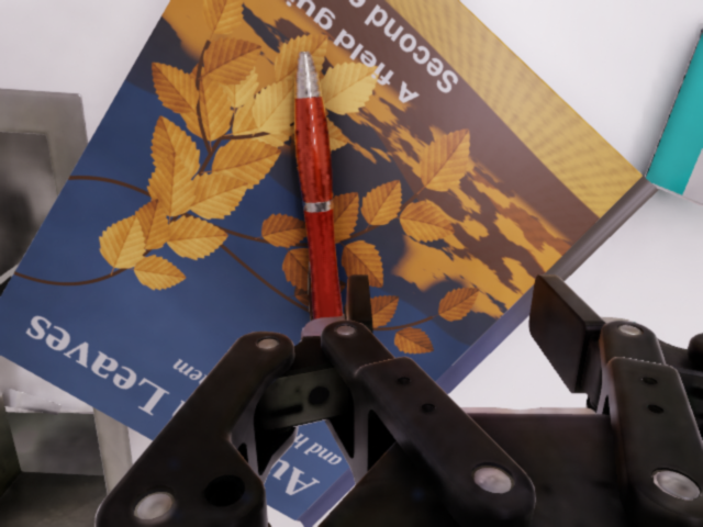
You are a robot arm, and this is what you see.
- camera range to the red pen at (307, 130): 177 mm.
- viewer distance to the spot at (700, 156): 203 mm.
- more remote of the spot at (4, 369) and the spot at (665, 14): The spot at (4, 369).
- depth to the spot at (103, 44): 218 mm.
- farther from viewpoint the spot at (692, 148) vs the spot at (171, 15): The spot at (692, 148).
